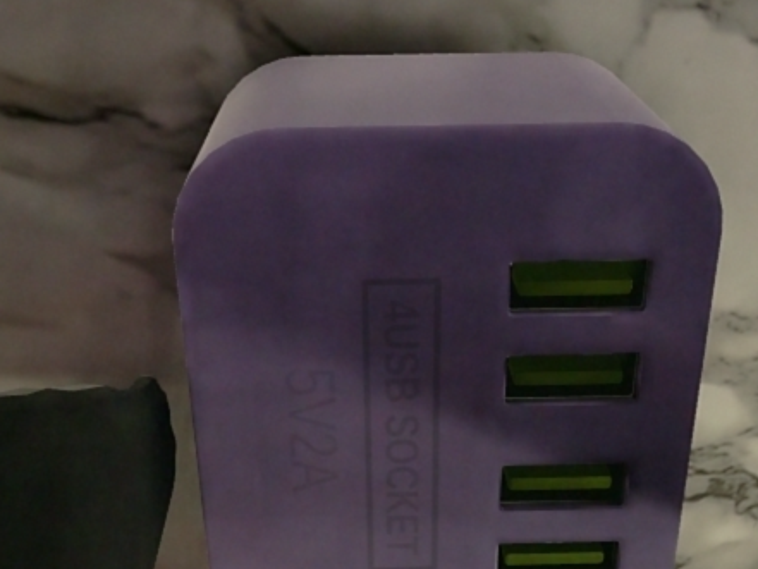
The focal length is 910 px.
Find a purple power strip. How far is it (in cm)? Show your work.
Pixel: (528, 256)
Endpoints: (187, 370), (702, 370)
Size in pixels = 702 - 187 = 515 px
True size ≈ 4.8 cm
Depth = focal length × true size / size in pixels = 910 × 4.8 / 515 = 8.5 cm
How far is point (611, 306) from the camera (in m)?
0.09
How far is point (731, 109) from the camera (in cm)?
13.9
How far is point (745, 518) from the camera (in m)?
0.18
